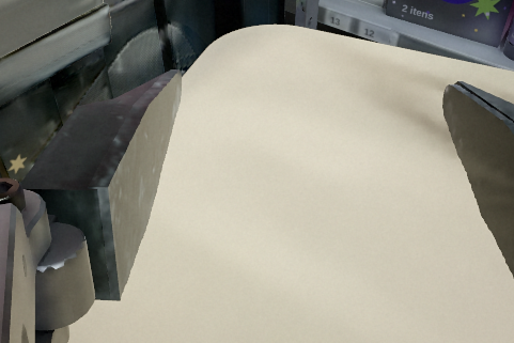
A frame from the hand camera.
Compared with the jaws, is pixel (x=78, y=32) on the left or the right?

left

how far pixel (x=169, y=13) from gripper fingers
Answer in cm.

42.4 cm

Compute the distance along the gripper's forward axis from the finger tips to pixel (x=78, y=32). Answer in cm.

26.9 cm

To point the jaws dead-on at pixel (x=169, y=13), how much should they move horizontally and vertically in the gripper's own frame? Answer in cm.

11.3 cm left / 9.6 cm down

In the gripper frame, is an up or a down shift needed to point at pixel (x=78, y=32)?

down

